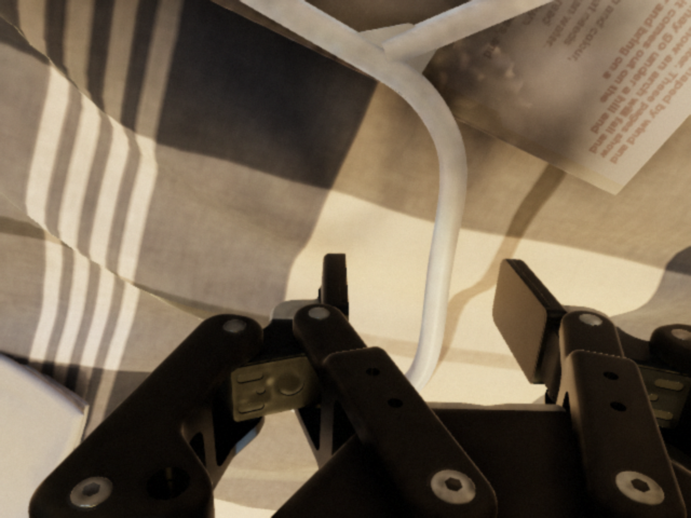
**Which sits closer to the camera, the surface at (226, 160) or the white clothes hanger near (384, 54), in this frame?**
The white clothes hanger near (384, 54)

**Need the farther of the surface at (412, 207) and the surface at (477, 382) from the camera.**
The surface at (477, 382)

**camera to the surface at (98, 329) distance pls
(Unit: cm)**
25.0 centimetres

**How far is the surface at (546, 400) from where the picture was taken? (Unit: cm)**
13.2 centimetres

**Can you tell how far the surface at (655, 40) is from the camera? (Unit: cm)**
14.4 centimetres

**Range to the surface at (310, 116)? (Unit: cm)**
17.6 centimetres

